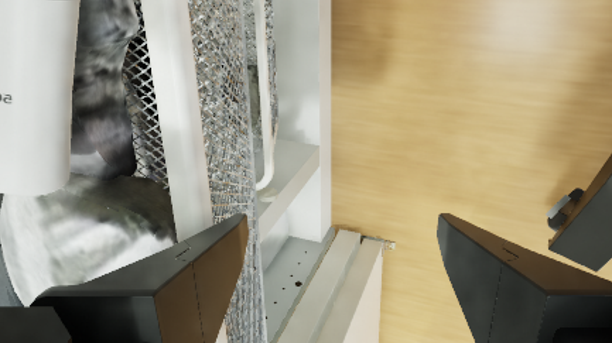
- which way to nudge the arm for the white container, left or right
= left
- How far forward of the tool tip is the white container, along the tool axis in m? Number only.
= 0.018
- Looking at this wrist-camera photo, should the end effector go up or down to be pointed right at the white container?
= up
